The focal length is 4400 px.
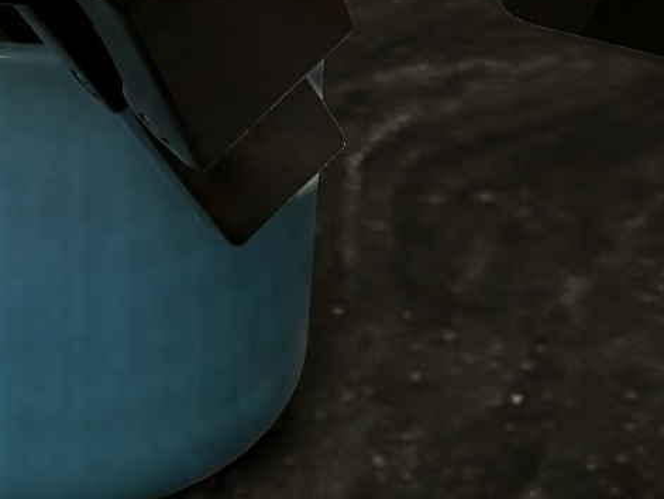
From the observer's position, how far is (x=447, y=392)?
67.9 centimetres

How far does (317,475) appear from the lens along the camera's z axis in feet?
2.17

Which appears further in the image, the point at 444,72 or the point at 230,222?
the point at 444,72

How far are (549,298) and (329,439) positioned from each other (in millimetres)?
53

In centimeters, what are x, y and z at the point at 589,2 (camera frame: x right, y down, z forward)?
(5.1, -4.8, 86.2)

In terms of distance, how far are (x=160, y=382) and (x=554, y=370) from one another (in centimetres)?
8.3

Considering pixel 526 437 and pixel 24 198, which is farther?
pixel 526 437

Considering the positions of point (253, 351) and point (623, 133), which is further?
point (623, 133)

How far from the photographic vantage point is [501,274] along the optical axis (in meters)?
0.71

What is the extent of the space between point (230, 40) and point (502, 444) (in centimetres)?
16.8

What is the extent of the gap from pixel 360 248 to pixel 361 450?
5.3 cm

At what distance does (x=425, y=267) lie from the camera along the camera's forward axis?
2.317 feet

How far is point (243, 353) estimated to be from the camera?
2.092 ft

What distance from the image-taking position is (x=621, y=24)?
1.03m

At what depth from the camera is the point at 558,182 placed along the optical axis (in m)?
0.73

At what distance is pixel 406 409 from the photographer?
26.59 inches

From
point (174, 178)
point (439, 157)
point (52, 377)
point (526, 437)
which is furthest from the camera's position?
point (439, 157)

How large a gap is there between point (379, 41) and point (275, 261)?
0.13 m

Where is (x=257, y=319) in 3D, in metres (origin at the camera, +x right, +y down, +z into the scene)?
(-0.011, 0.010, 0.637)

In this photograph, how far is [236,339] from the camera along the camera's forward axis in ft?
2.08

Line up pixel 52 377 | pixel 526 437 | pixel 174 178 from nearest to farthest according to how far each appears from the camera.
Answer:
pixel 174 178 < pixel 52 377 < pixel 526 437

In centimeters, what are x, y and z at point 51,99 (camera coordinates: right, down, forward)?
(-3.8, -2.0, 59.6)

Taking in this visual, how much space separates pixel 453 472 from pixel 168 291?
6.6 centimetres
